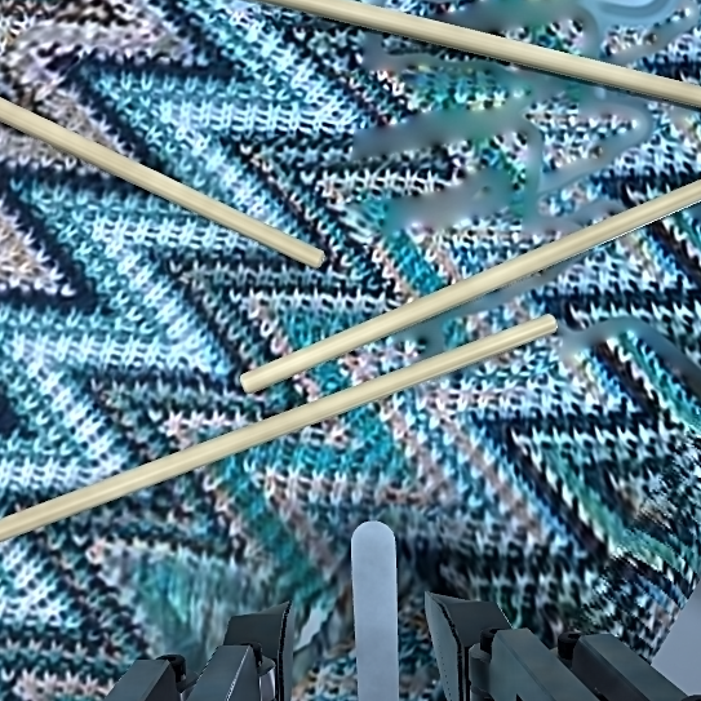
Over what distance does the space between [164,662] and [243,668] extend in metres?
0.01

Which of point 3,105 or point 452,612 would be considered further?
point 3,105

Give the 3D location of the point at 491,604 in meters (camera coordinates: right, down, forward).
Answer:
(0.029, 0.053, 0.191)

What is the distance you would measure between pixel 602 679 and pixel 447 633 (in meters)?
0.05

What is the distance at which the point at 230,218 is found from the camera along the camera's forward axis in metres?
0.28

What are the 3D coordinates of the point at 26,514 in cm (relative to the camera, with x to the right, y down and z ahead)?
(-9.2, 4.6, 26.2)

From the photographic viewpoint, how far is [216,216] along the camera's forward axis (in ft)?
0.91

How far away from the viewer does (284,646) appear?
0.18 m

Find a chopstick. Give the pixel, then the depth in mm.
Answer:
(203, 449), 266 mm

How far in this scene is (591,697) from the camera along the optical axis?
0.403ft

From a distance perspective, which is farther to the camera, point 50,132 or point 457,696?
point 50,132

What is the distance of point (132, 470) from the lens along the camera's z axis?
0.870ft

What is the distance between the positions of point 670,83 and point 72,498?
0.22 m

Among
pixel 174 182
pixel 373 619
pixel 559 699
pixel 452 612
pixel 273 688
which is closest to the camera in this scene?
pixel 559 699

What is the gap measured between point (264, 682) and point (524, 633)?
4.5cm

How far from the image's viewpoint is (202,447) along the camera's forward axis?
0.873 ft

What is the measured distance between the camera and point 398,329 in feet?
0.90

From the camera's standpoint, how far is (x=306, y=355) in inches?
10.67
